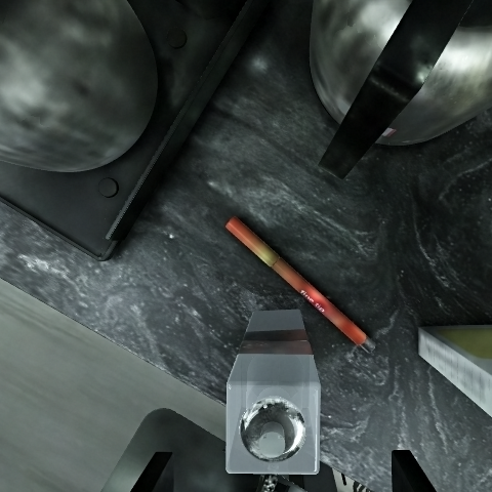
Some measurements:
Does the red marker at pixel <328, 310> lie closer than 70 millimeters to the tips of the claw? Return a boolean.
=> false
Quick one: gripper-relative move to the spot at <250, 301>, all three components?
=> left by 30 millimeters; up by 46 millimeters; forward by 162 millimeters
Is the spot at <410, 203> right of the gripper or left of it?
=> right
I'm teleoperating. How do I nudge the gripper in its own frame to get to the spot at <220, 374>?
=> left by 59 millimeters; down by 24 millimeters; forward by 168 millimeters
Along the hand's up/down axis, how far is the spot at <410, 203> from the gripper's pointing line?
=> up by 139 millimeters
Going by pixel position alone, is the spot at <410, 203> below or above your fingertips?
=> above
